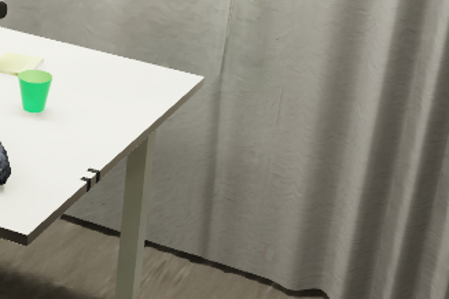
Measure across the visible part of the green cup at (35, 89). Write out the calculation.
Actual span ~ 10.3 cm
Edges: (35, 69), (35, 113)
Span in pixels = 113 - 69 = 44 px
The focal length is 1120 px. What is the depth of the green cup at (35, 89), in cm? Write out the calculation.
Depth = focal length * actual span / span in pixels = 1120 * 10.3 / 44 = 262.2 cm
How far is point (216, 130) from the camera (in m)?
3.249
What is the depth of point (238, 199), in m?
3.298
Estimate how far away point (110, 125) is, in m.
2.482
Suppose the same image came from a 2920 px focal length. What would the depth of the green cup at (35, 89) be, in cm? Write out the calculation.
Depth = focal length * actual span / span in pixels = 2920 * 10.3 / 44 = 683.5 cm
